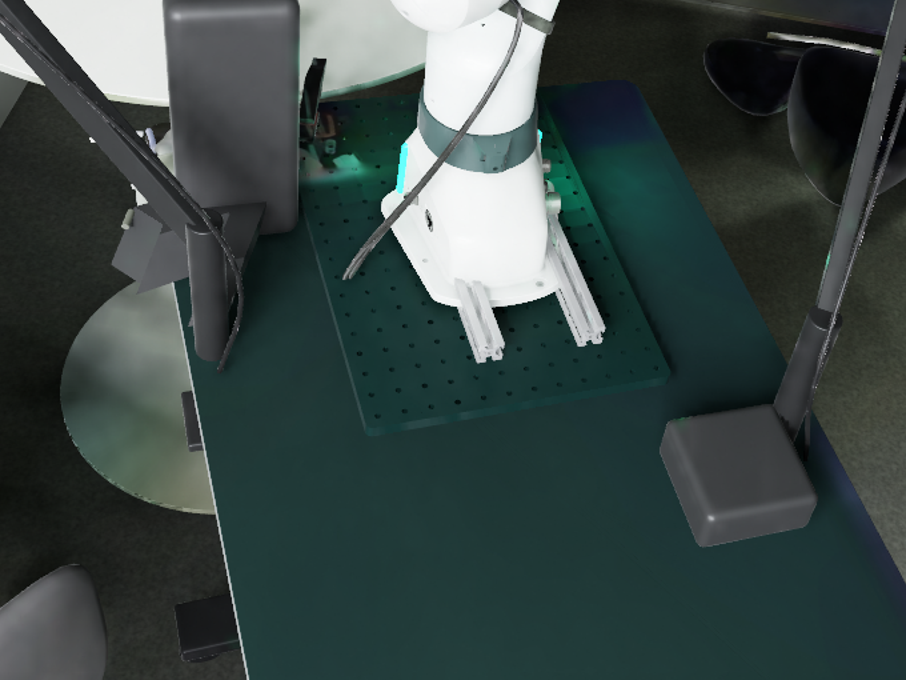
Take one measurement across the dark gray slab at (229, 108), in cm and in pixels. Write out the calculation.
Real size ≈ 11.8 cm
Endpoints: (169, 108), (299, 108)
Apparent size = 299 - 169 = 130 px
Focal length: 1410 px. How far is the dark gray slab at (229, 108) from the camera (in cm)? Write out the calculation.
Depth = focal length · real size / apparent size = 1410 · 11.8 / 130 = 128.0 cm
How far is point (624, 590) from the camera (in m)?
1.231
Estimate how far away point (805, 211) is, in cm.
325.6
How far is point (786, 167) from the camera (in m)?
3.355
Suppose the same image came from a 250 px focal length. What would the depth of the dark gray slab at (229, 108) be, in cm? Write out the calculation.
Depth = focal length · real size / apparent size = 250 · 11.8 / 130 = 22.7 cm
